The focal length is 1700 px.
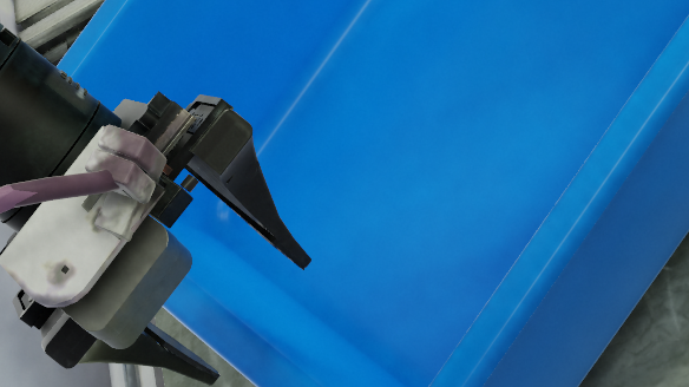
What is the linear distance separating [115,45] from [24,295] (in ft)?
0.686

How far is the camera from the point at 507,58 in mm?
866

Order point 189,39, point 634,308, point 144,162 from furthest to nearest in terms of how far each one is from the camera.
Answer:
point 189,39, point 634,308, point 144,162

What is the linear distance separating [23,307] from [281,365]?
11.4 cm

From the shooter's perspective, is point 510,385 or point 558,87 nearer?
point 510,385

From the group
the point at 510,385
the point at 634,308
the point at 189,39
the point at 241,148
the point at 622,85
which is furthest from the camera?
the point at 189,39

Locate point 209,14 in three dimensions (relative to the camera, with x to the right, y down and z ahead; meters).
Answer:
(-0.070, -0.092, 0.877)

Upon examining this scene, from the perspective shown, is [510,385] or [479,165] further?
[479,165]

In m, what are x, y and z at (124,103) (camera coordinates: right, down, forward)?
(-0.085, -0.035, 0.659)

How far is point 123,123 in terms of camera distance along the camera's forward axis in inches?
24.52

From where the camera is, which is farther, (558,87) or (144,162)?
(558,87)

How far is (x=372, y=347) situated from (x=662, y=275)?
15.0 centimetres

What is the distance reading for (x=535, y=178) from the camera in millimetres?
828

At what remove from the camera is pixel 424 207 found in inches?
33.71

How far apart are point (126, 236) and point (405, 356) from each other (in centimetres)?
31.7

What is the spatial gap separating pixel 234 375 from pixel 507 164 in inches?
7.07

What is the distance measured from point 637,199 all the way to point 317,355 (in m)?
0.157

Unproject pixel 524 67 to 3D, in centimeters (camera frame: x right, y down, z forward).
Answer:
(9.1, -6.3, 85.9)

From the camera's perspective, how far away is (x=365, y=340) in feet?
2.756

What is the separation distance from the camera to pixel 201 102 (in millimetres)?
629

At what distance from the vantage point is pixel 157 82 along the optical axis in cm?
87.5

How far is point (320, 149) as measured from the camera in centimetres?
90.8

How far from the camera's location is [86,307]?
53.5 centimetres
